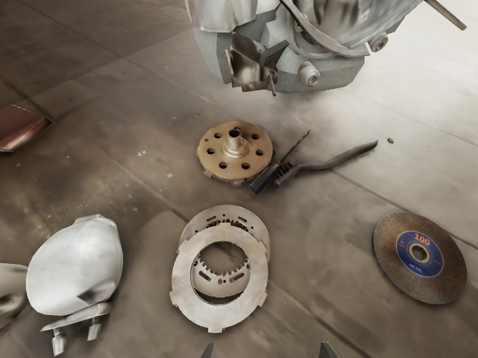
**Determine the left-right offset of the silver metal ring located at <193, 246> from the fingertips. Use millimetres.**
73 mm to the left

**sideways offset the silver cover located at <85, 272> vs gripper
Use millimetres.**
142 mm to the left

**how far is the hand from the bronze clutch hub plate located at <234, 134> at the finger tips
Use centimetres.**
Approximately 22.0 cm

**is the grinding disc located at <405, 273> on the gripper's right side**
Yep

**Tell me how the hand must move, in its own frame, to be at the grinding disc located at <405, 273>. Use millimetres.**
153 mm to the right, then 32 mm down, then 92 mm forward

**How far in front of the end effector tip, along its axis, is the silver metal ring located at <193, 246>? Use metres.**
Approximately 0.101 m

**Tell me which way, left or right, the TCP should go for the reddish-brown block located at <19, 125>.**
Left

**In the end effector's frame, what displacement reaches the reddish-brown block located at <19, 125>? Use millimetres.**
342 mm to the left, then 122 mm up, then 210 mm forward

